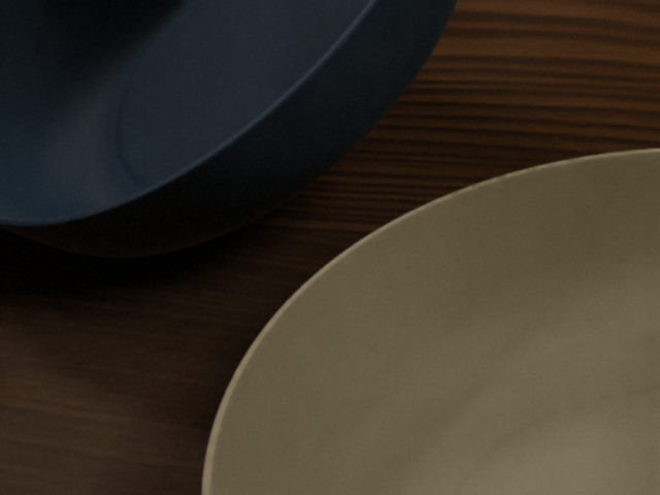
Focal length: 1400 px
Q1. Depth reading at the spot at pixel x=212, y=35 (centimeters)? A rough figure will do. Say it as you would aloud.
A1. Forty-nine centimetres

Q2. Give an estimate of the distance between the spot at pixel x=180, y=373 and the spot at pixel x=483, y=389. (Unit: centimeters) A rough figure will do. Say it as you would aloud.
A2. Nine centimetres

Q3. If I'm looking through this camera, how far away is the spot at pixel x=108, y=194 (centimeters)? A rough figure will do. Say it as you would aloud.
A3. Forty-seven centimetres

